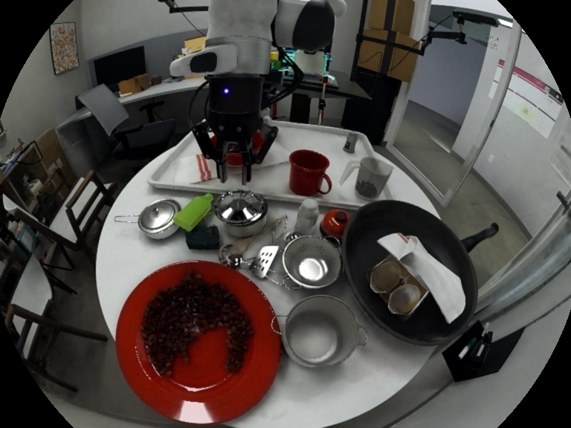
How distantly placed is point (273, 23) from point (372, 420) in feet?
2.868

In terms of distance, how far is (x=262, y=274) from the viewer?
13.04 inches

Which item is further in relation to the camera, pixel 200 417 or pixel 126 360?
pixel 126 360

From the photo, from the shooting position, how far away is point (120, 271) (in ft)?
0.989

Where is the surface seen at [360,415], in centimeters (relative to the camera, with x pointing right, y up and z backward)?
(23.1, -61.8, -38.9)

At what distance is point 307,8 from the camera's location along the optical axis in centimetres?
19.0

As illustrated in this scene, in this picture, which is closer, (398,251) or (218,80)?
(218,80)

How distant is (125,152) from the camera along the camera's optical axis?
1.069m

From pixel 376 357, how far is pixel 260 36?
46.8 cm

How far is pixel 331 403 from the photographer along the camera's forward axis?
19.8cm

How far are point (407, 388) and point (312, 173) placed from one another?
2.574 feet

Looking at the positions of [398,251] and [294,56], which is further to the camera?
[294,56]

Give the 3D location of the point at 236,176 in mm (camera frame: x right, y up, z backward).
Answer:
(-125, 96, -515)

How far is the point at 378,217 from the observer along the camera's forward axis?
42.7cm

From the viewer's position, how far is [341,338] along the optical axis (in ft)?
0.864

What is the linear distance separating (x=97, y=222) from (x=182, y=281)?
1.657m

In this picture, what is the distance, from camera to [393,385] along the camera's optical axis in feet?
0.689
